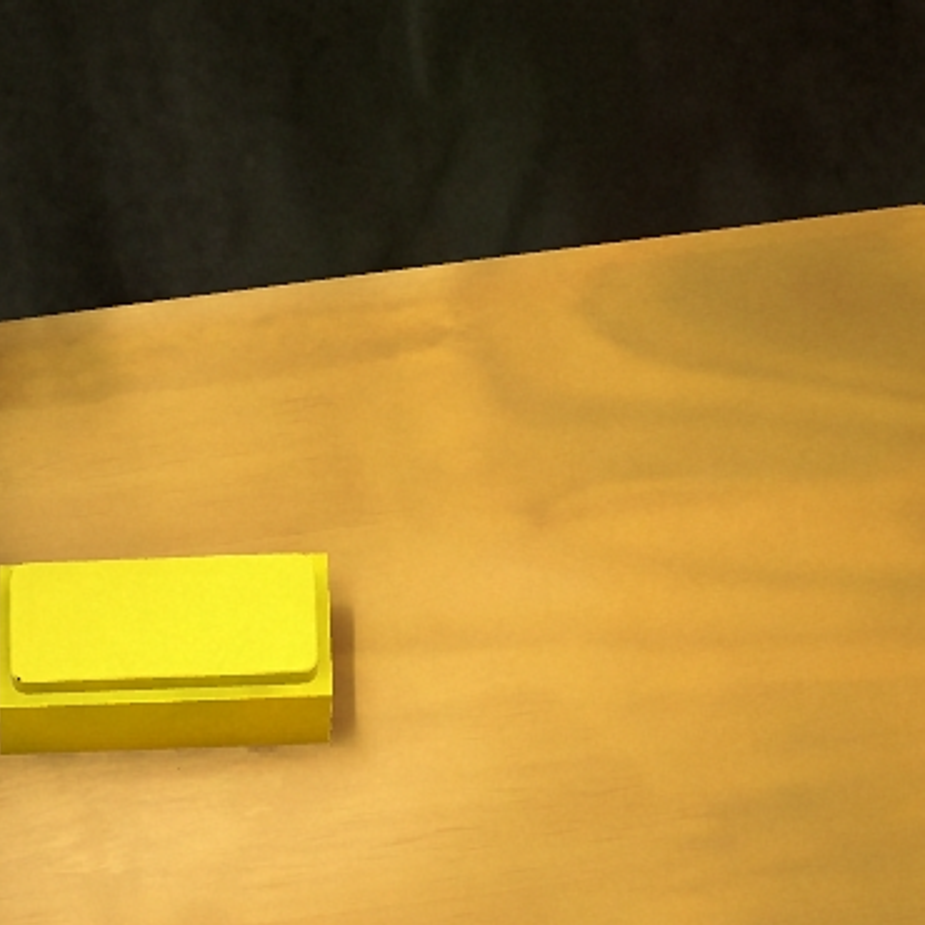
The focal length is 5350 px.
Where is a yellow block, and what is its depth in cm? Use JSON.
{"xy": [73, 646], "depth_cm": 101.3}
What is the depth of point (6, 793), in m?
1.025
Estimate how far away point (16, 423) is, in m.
1.069
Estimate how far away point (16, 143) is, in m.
2.167
